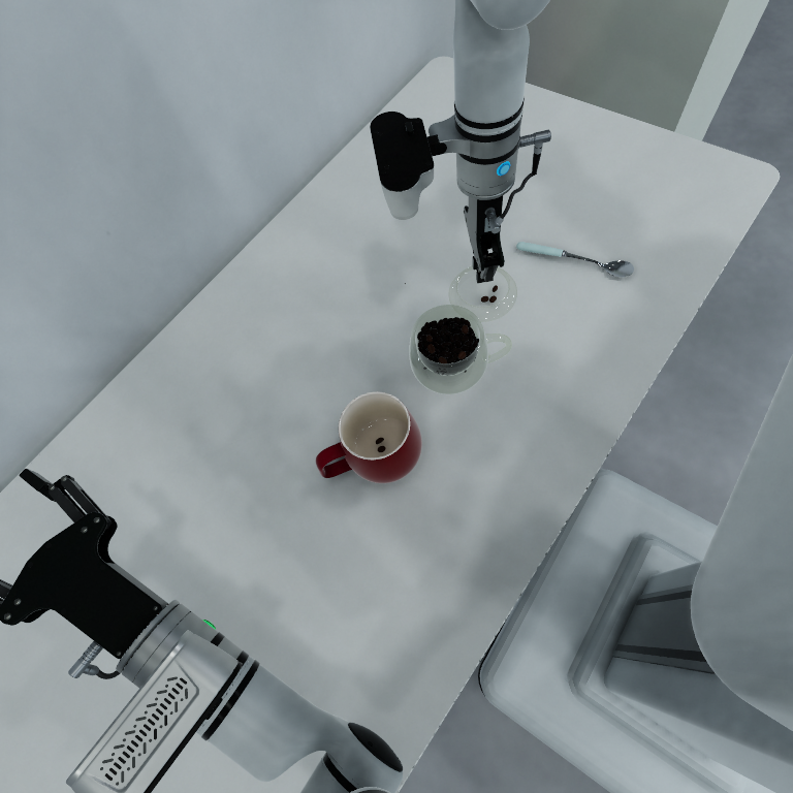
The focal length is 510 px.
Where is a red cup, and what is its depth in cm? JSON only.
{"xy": [385, 409], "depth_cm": 60.8}
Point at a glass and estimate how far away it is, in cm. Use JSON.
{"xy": [423, 372], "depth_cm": 59.1}
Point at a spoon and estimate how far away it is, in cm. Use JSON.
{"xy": [615, 268], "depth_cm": 67.7}
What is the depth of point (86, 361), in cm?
68.3
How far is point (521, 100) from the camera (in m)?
0.41
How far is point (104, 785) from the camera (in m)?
0.27
